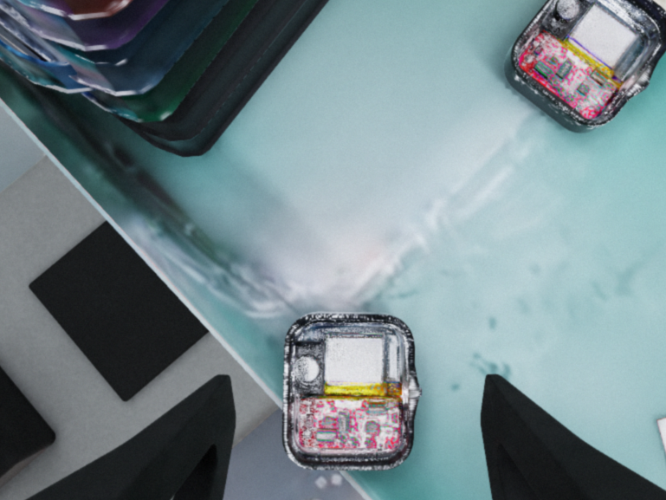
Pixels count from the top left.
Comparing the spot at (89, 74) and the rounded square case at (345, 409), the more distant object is the rounded square case at (345, 409).
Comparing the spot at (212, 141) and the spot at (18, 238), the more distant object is the spot at (18, 238).
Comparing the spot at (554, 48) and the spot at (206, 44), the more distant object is the spot at (554, 48).
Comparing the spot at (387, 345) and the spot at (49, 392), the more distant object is the spot at (49, 392).
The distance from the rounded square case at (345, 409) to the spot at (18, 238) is 27.5 inches.
